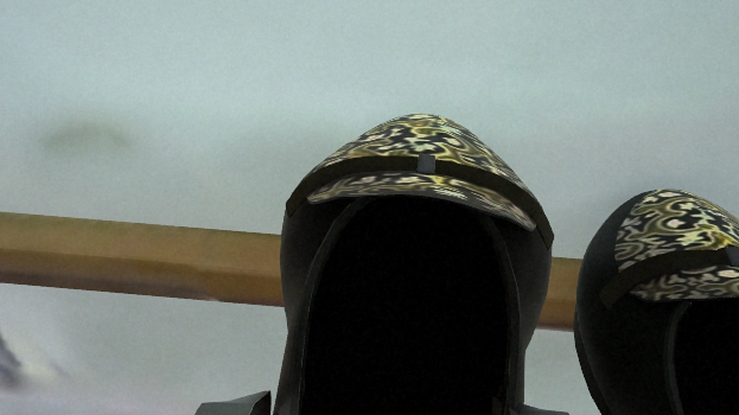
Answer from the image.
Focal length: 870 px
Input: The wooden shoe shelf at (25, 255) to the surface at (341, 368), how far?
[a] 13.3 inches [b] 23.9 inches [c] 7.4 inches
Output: c
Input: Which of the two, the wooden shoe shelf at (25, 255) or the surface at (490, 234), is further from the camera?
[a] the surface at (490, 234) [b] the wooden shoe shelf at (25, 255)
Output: b
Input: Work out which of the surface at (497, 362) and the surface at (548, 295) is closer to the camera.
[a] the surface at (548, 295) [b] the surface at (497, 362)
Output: b
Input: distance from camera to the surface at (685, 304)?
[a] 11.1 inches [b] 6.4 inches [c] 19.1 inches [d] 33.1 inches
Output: a
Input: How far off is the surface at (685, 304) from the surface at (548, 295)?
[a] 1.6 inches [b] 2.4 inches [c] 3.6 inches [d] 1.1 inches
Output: c
